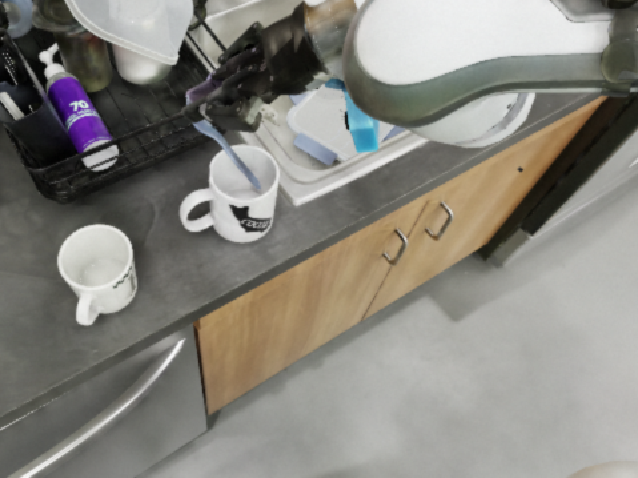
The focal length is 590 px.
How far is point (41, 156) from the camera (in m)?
0.749
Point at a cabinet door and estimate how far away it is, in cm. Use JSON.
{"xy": [444, 241], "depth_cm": 133.5}
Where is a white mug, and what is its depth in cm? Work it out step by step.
Position in the image: (93, 269)
Opposite edges: (84, 226), (114, 311)
Size in pixels = √((114 - 84)² + (311 - 226)²) = 90 px
True size ≈ 11.2 cm
Depth = focal length × true size / size in pixels = 590 × 11.2 / 90 = 73.4 cm
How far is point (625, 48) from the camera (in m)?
0.295
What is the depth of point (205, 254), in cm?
77.1
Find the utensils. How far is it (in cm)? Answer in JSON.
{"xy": [209, 128], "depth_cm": 66.4}
